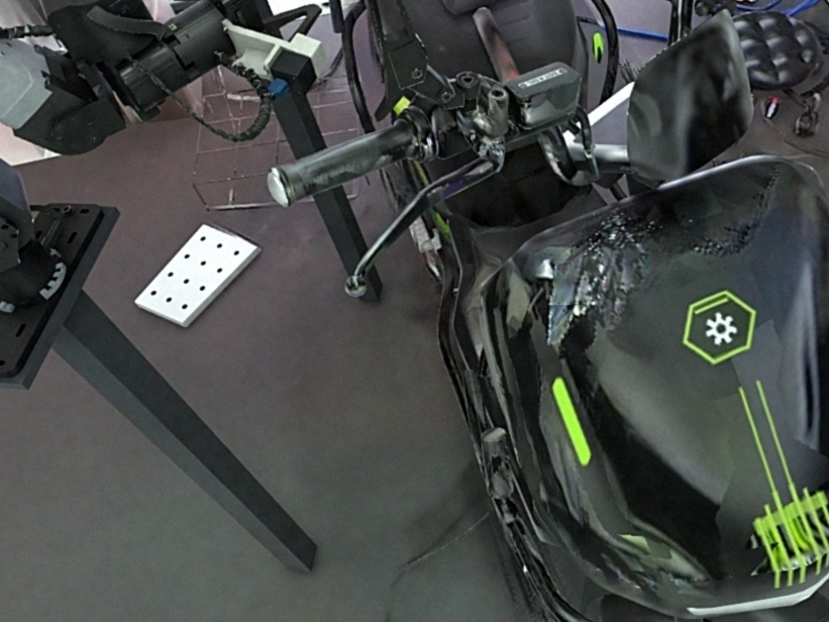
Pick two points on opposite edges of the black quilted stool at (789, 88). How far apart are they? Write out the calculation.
Actual size ≈ 32.0 cm
Edges: (770, 11), (801, 132)
Size in the image = √((801 - 770)² + (132 - 11)²) = 125 px
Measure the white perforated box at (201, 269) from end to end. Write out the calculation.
Actual size ≈ 24.7 cm
Edges: (157, 315), (233, 237)
Size in the image = √((233 - 157)² + (315 - 237)²) = 109 px
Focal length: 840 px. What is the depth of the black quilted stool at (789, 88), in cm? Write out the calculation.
Depth = focal length × actual size / size in the image = 840 × 32.0 / 125 = 215.0 cm
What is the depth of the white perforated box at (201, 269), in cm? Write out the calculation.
Depth = focal length × actual size / size in the image = 840 × 24.7 / 109 = 190.3 cm
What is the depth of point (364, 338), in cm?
184.2
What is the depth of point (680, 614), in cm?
86.3
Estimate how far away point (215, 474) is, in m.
1.174
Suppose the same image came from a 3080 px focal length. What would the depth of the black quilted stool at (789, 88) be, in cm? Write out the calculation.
Depth = focal length × actual size / size in the image = 3080 × 32.0 / 125 = 788.5 cm
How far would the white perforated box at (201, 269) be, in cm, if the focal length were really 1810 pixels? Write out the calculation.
Depth = focal length × actual size / size in the image = 1810 × 24.7 / 109 = 410.2 cm
